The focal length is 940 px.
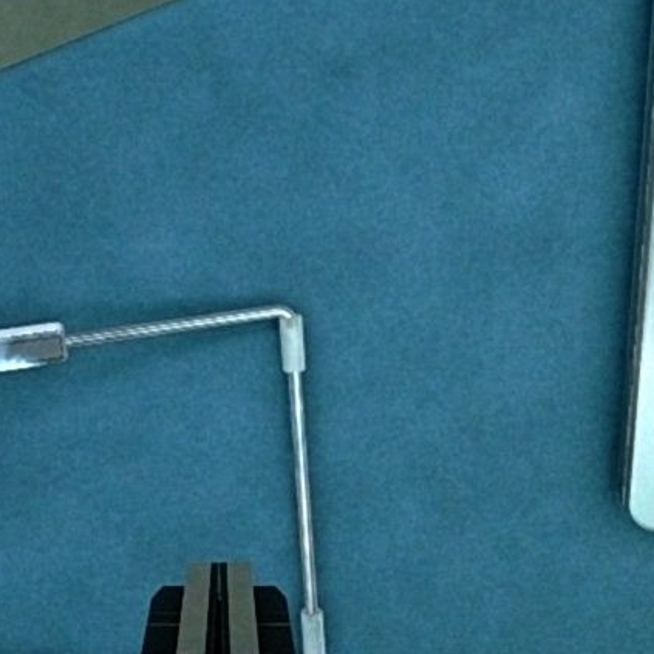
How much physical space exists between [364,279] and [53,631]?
188 millimetres

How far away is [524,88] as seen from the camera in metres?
0.349

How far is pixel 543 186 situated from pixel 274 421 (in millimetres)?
134

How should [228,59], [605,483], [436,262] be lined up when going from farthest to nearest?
1. [605,483]
2. [436,262]
3. [228,59]

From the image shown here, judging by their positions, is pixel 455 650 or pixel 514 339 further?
pixel 455 650

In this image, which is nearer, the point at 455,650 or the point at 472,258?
the point at 472,258

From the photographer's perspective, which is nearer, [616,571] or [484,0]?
[484,0]

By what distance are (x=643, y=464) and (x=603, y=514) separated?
0.033 metres

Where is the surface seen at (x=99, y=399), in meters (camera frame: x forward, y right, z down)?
(0.356, -0.087, 0.028)

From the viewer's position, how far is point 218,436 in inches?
14.33

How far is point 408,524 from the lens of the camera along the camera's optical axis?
0.380 m

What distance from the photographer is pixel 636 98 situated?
35.4cm

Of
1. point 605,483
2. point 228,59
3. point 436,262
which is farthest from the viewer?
point 605,483

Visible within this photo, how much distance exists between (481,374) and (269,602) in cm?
19.5

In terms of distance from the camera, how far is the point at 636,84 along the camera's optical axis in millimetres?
353

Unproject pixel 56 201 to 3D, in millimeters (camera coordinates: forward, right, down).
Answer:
(339, -100, -46)

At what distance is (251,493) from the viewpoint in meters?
0.370

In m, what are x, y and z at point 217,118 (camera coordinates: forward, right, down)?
(0.339, -0.040, -0.076)

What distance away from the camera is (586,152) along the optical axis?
35.6 cm

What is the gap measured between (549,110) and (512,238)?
0.158ft

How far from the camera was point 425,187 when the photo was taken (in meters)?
0.353

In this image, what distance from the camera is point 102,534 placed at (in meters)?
0.367

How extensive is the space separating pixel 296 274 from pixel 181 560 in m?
0.123
